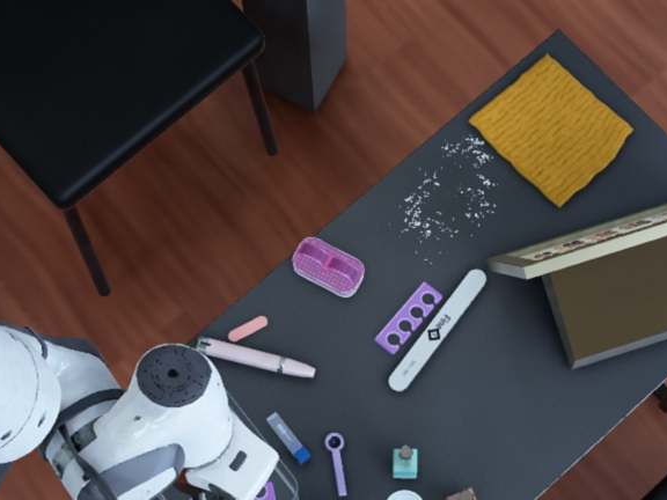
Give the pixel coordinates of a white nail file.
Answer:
(478, 280)

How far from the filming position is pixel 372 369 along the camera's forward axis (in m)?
2.07

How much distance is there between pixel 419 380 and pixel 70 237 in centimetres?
100.7

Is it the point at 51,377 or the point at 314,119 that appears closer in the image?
the point at 51,377

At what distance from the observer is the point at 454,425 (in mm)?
2051

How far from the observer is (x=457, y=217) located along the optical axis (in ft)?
6.99

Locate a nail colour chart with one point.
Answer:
[610, 281]

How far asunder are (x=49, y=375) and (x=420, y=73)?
1575 mm

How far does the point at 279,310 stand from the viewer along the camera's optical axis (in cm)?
209.7

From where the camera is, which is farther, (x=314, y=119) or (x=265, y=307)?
(x=314, y=119)

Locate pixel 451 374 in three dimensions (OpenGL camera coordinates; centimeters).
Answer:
(13.5, -14.3, -207.0)

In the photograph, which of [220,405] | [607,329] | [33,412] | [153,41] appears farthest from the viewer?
[153,41]

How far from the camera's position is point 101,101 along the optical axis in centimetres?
249.8

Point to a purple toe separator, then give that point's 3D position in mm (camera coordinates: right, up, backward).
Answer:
(408, 306), at (86, -65, -2088)

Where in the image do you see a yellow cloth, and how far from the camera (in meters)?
[555, 125], 2.155 meters

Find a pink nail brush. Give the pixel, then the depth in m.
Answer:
(306, 264), 2.091 m

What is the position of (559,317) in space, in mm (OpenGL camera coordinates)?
(257, -77, -2042)

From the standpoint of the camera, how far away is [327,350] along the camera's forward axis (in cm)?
208.2

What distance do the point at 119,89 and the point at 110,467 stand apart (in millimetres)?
927

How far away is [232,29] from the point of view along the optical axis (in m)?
2.53

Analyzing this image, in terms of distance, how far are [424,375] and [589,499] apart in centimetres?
79.0

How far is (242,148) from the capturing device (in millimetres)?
2955
